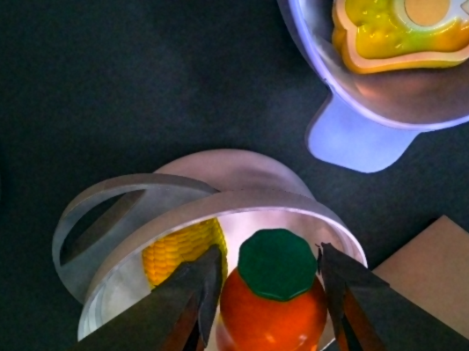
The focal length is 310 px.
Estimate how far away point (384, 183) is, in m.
0.194
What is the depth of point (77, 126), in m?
0.126
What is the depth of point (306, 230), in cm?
18.2
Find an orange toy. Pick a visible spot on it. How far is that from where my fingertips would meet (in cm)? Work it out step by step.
Where the fingertips would meet: pixel (268, 252), depth ~ 11.1 cm
Orange toy: pixel (272, 283), depth ~ 8.1 cm
Forward = object depth - fingertip depth = 8.1 - 11.1 = -3.0 cm
Right of the fingertips ~ 0.2 cm
Down from the fingertips ~ 0.1 cm
Distance = sqrt(forward**2 + right**2 + down**2) = sqrt((-3.0)**2 + 0.2**2 + 0.1**2) = 3.0 cm
